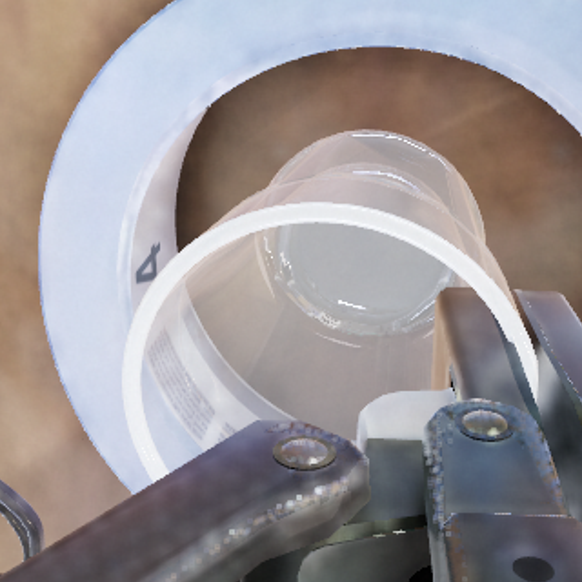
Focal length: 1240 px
What's the depth to the blue tape roll located at (84,297)?
=> It's roughly 195 millimetres from the lens.
Between point (2,110) and point (122,535), what's closest to the camera?
=> Pretty sure it's point (122,535).
Which is more close to camera, point (122,157) or point (546,406)?
=> Point (546,406), by the look of it.
Please estimate how far the blue tape roll located at (84,297) lies from point (317,22).
=> Approximately 57 millimetres.
What's the distance from my viewpoint to point (397,550)?
=> That's 120 millimetres.
Depth of point (317,22) from the viewer?
=> Roughly 174 millimetres from the viewpoint.
Tell me how far into the scene point (541,44) sits, measured from the camera.
=> It's roughly 170 millimetres from the lens.
